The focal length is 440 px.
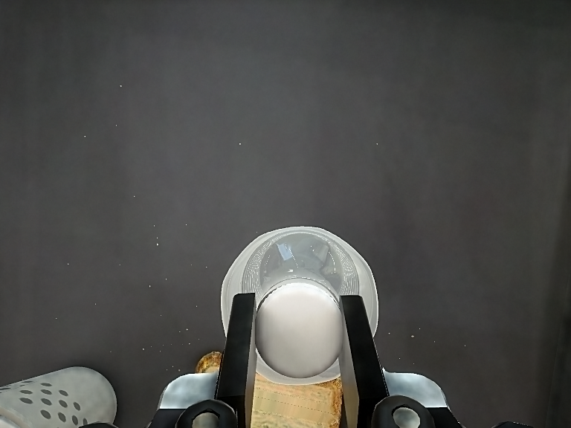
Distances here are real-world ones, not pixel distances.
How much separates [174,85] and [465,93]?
213mm

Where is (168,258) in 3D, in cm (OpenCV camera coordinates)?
(-8.5, 3.3, 32.0)

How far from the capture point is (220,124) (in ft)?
1.05

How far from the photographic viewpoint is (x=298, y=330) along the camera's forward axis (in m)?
0.12

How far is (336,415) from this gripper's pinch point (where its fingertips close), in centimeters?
21.4

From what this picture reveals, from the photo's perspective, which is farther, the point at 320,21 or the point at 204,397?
the point at 320,21

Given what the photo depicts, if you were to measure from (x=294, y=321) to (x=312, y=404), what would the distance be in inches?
8.57

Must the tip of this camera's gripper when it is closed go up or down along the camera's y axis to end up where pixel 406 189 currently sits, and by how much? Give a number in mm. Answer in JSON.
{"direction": "up", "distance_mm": 49}

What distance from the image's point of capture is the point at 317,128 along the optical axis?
0.32m

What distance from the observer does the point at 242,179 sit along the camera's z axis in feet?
1.05

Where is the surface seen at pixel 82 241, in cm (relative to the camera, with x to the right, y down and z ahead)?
(-14.7, 2.0, 31.9)

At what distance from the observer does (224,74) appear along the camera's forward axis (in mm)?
322

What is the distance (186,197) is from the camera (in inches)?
12.61

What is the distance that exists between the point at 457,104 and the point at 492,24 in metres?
0.07

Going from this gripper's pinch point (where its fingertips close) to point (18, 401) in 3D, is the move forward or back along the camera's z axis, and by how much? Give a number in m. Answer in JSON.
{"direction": "forward", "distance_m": 0.090}

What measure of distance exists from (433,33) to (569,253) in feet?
0.62

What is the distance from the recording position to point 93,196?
0.32 meters

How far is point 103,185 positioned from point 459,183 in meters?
0.26

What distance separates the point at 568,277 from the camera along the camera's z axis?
0.32 meters

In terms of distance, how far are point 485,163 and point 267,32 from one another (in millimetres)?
186

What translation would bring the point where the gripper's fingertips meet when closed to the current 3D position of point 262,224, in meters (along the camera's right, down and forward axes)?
(-0.020, -0.024, 0.191)

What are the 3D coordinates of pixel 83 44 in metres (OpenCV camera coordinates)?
(-0.147, -0.123, 0.320)

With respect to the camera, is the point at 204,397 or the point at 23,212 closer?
the point at 204,397

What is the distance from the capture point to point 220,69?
32.2cm

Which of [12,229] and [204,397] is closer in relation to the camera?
[204,397]
